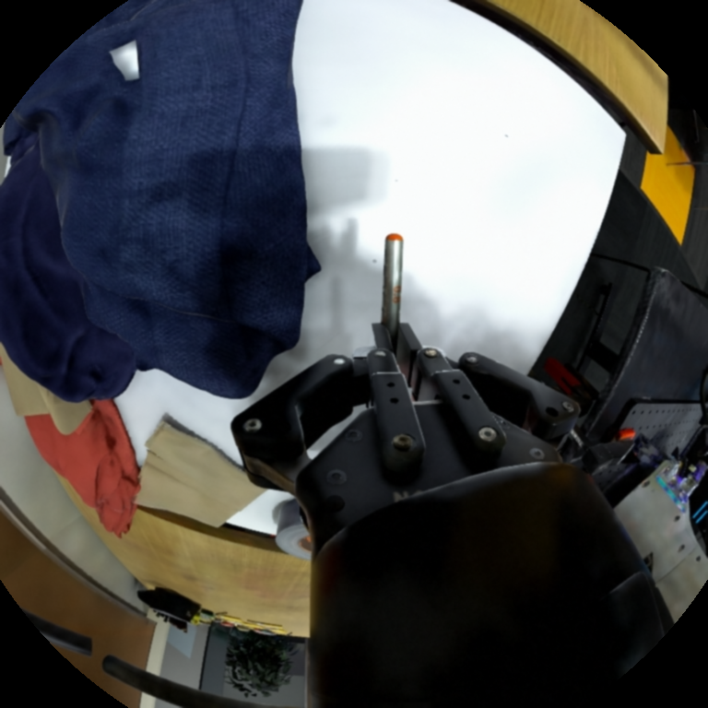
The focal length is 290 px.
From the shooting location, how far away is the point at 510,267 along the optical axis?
235 mm

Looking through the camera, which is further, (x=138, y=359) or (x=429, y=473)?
(x=138, y=359)

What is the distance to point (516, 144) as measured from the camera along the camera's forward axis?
0.593ft

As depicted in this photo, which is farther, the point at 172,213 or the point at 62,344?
the point at 62,344

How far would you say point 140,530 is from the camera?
464 millimetres

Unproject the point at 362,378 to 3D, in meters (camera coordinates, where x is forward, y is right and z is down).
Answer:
(0.120, 0.004, 0.010)

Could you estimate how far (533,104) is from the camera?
0.520 ft

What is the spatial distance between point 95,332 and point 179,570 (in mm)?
807

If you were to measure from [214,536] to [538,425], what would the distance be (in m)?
0.596

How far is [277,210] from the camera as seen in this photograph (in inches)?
7.13

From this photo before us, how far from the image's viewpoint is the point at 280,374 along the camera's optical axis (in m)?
0.278

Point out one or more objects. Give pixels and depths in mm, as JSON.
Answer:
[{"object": "creased brown sheet", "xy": [210, 486], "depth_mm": 357}]

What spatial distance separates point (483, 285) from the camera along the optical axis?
243mm

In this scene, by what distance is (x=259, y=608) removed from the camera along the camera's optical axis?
75.1cm

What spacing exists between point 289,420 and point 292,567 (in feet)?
2.045

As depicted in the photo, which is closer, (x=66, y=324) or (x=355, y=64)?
(x=355, y=64)

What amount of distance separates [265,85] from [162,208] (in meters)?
0.109

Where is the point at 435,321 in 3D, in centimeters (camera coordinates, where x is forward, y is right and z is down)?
(25.8, 7.5, -3.0)
